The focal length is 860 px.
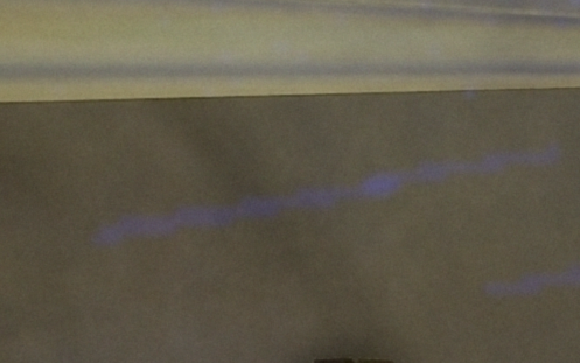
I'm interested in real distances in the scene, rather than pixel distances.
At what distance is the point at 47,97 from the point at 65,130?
0.085 m

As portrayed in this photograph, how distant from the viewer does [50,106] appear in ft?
0.472

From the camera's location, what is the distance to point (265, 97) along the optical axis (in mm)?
175

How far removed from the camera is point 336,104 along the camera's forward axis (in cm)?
18.7

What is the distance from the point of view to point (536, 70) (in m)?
0.373

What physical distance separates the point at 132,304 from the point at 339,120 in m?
0.064

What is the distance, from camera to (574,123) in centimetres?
24.5

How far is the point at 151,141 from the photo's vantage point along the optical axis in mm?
155

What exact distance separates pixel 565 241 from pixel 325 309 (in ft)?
0.288

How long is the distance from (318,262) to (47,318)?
6.0cm

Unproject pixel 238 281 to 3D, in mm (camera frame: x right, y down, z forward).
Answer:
(-10, 19, 163)

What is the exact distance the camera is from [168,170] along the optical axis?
0.514 feet

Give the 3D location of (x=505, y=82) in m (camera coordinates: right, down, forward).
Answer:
(0.087, -0.040, 0.356)

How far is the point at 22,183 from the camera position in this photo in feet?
0.453

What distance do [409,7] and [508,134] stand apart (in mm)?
114

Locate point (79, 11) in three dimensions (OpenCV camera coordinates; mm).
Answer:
(-58, -47, 235)

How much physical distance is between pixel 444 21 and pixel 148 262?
0.216 m

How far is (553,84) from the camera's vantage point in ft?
1.241
